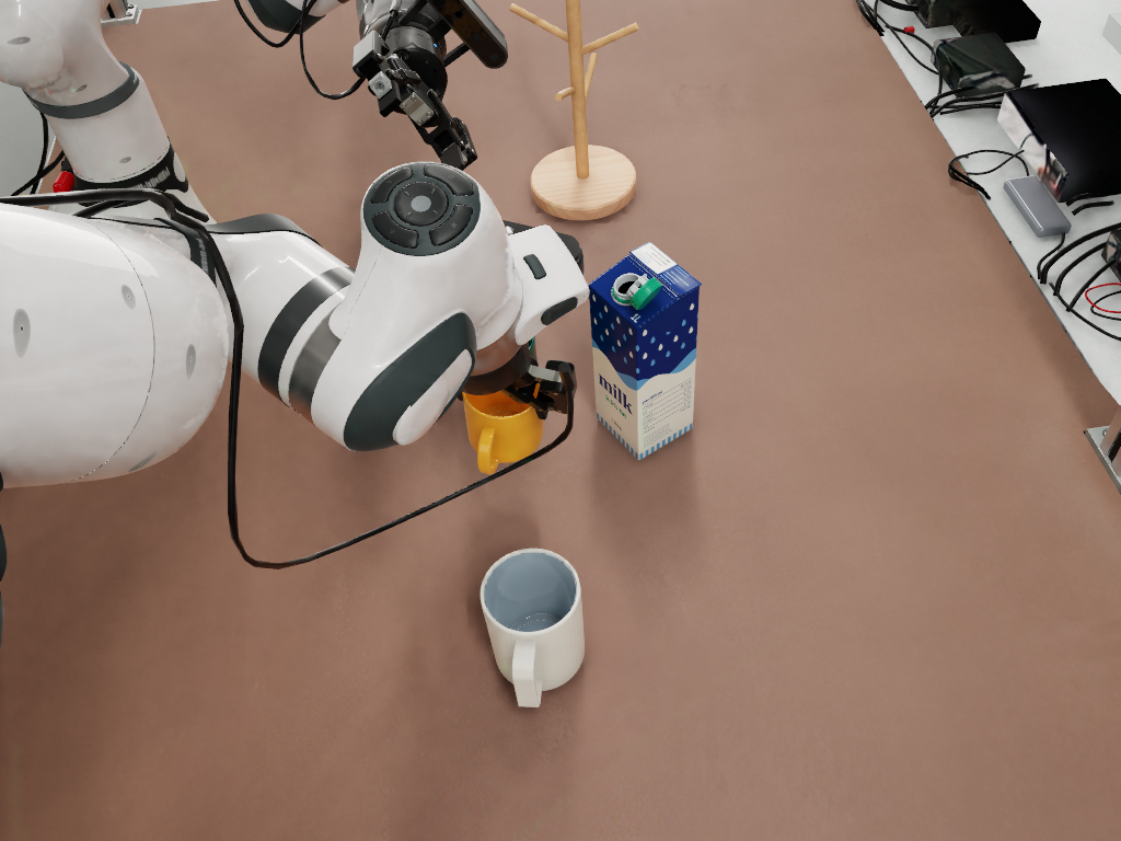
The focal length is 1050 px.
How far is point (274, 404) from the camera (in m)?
1.138
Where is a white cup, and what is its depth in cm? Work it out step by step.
Location: (539, 659)
Opposite edges: (518, 549), (555, 687)
Apparent span = sqrt((555 - 518)^2 + (687 - 549)^2) = 143 px
Actual span: about 12.4 cm
Depth = focal length * actual span / apparent span = 1050 * 12.4 / 143 = 91.0 cm
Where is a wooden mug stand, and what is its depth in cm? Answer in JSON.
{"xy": [567, 188], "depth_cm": 131.8}
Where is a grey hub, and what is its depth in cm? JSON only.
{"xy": [1039, 211], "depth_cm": 124.9}
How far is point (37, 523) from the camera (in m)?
1.053
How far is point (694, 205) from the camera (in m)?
1.314
